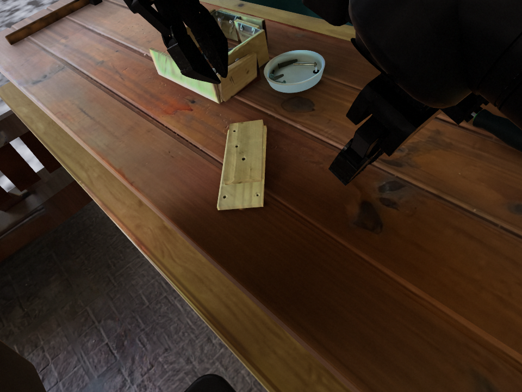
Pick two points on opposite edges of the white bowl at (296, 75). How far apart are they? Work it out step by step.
True size ≈ 10.1 cm
Edges: (267, 80), (325, 61)
Size in the image = √((325 − 267)² + (80 − 61)²) = 61 px
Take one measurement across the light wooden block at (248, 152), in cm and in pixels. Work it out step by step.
True size ≈ 5.3 cm
Edges: (226, 152), (262, 152)
Size in the image = 262 − 226 = 36 px
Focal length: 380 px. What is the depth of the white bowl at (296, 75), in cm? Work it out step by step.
Depth = focal length × true size ÷ size in the image = 380 × 10.1 ÷ 61 = 62.9 cm
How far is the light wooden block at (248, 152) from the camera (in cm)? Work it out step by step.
Depth = focal length × true size ÷ size in the image = 380 × 5.3 ÷ 36 = 55.9 cm
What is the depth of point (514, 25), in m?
0.132
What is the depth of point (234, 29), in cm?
76.2
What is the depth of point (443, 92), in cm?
16.6
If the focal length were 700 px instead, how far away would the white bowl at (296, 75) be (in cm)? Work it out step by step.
Depth = focal length × true size ÷ size in the image = 700 × 10.1 ÷ 61 = 115.9 cm
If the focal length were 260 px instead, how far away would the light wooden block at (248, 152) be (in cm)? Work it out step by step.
Depth = focal length × true size ÷ size in the image = 260 × 5.3 ÷ 36 = 38.3 cm
